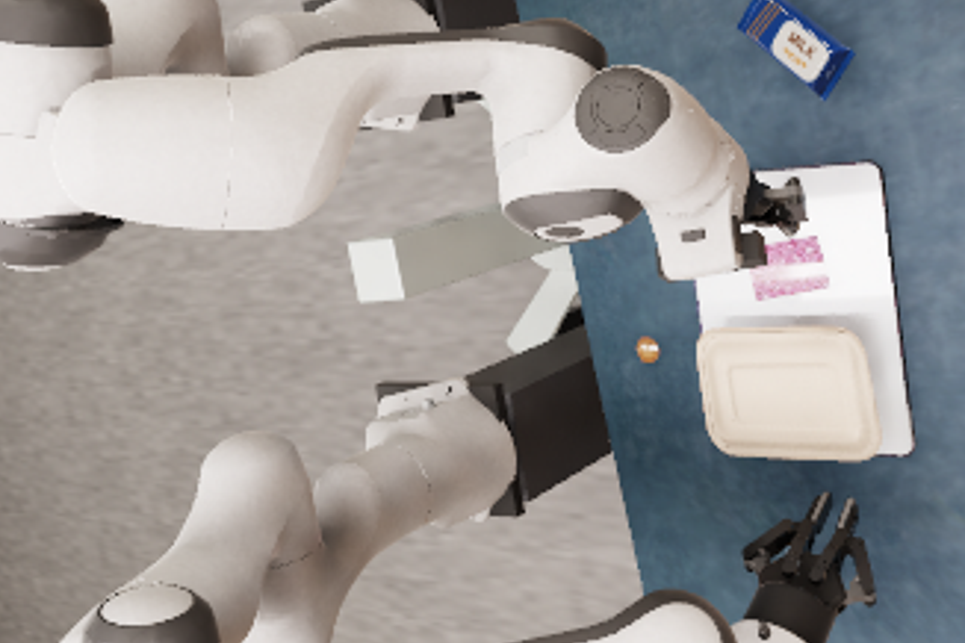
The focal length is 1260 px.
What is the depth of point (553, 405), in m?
1.625
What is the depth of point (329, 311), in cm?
275.1
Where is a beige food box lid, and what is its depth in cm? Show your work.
Location: (804, 402)
Opposite edges: (789, 330), (789, 457)
Size in pixels = 457 - 330 = 127 px
Actual size: about 13.4 cm
Distance = focal length * actual size / size in pixels = 1260 * 13.4 / 127 = 132.9 cm
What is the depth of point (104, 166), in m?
0.842
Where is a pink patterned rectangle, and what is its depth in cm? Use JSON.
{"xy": [780, 275], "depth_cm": 130.8}
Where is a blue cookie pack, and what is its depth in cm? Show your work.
Location: (821, 66)
Opposite edges: (749, 6), (840, 78)
Size in pixels = sqrt((840 - 749)^2 + (78 - 6)^2) = 116 px
Actual size: about 12.0 cm
Distance = focal length * actual size / size in pixels = 1260 * 12.0 / 116 = 130.3 cm
